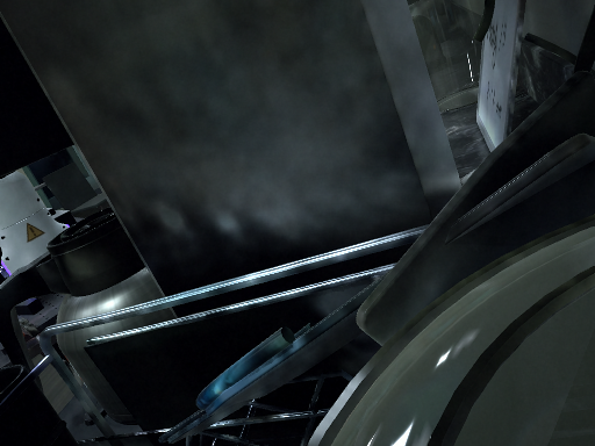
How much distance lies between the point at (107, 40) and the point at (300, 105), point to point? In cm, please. 10.1
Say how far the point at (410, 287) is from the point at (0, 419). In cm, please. 25.3
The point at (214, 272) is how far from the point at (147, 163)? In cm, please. 7.4
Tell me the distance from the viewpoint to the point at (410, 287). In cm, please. 10.9
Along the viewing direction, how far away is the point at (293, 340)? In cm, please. 13.3
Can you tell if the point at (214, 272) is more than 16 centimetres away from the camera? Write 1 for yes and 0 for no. 1
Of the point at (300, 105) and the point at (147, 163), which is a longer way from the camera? point at (147, 163)
